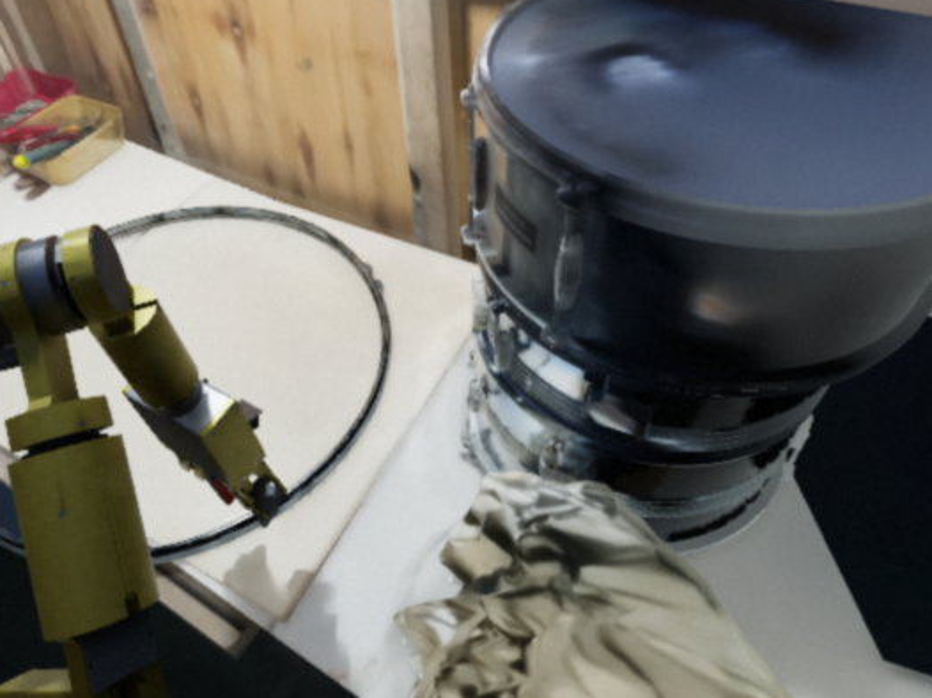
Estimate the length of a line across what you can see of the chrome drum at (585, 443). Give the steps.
Real size ≈ 34.2 cm
Endpoints: (466, 416), (777, 488)
Apparent size = √((777 - 466)² + (488 - 416)²) = 319 px
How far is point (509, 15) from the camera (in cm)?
62.0
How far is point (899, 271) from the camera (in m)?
0.468
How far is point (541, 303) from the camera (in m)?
0.578
